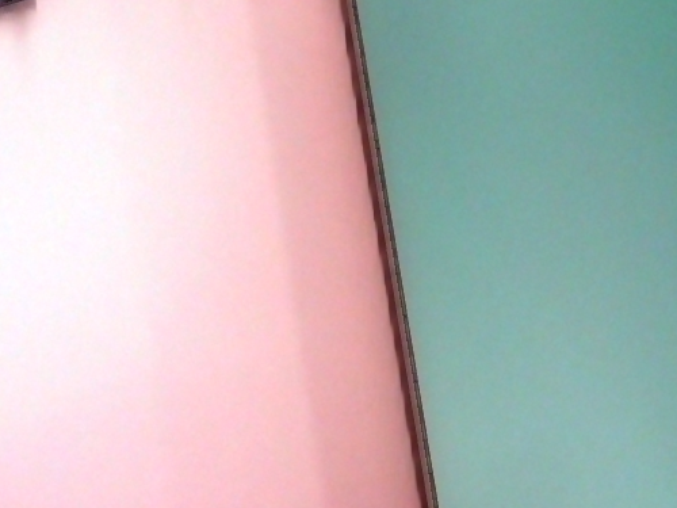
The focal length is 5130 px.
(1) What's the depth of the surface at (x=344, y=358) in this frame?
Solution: 100.8 cm.
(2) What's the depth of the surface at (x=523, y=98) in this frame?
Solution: 100.8 cm.
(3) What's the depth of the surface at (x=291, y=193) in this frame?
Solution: 102.7 cm.
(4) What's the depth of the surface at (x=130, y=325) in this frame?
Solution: 101.3 cm.
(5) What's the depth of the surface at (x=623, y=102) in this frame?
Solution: 100.7 cm.
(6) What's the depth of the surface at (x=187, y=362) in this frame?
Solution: 100.9 cm.
